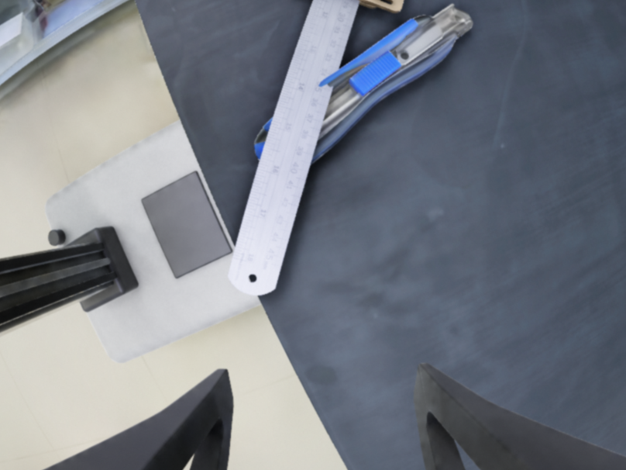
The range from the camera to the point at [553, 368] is 25 centimeters.
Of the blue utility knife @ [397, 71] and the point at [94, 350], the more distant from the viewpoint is the point at [94, 350].
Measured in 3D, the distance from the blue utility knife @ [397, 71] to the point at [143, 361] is 112 centimeters.
